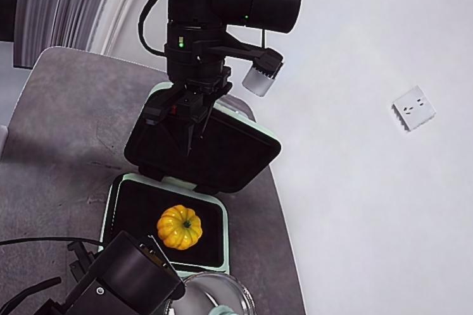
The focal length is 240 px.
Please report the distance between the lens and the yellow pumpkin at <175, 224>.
39.8 centimetres
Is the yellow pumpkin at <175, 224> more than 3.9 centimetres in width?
Yes
